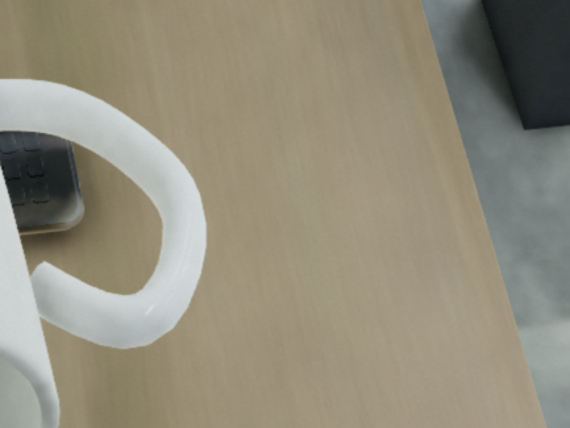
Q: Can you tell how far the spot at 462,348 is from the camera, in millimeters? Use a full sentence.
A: The distance from the camera to the spot at 462,348 comes out to 715 millimeters.
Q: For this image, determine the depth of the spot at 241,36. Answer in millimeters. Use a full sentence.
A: The depth of the spot at 241,36 is 769 millimeters.
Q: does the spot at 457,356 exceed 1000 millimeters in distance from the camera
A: no
